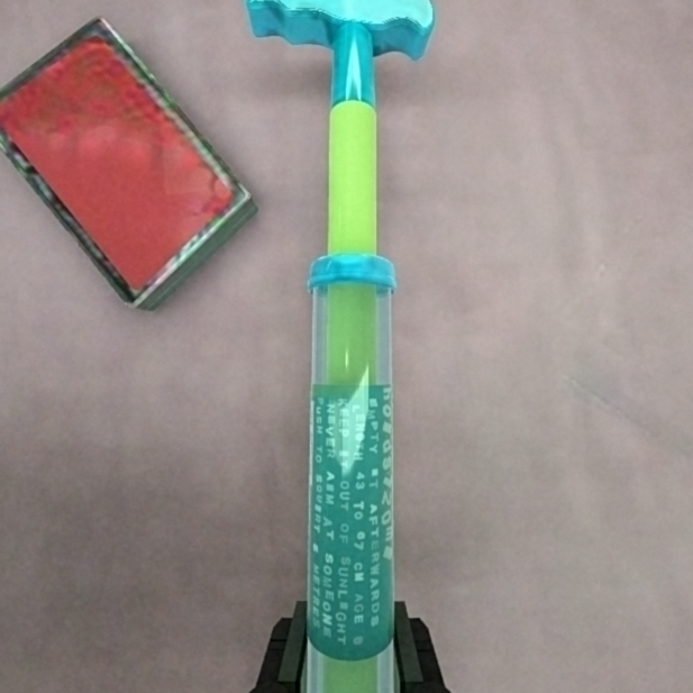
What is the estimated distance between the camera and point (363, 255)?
12.2 centimetres

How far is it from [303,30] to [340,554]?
190 mm

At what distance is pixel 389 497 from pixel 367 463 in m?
0.015

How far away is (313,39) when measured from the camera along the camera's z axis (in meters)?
0.146

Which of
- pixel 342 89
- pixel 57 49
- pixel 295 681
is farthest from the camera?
pixel 57 49

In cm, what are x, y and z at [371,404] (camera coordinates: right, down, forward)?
(0.8, 1.9, 12.1)

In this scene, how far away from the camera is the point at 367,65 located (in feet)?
0.443

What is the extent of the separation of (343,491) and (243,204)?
0.445 ft

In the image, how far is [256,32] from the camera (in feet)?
0.473

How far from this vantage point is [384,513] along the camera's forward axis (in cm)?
12.3

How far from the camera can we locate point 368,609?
0.386 ft

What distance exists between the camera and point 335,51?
13.8cm

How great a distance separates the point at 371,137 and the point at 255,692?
17.6cm

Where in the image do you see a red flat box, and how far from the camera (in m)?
[240, 225], 0.191 m

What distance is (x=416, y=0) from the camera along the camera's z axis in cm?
13.6

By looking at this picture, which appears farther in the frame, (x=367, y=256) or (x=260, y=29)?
(x=260, y=29)

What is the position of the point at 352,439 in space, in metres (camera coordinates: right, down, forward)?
(0.002, 0.029, 0.119)

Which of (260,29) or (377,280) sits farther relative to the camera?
(260,29)
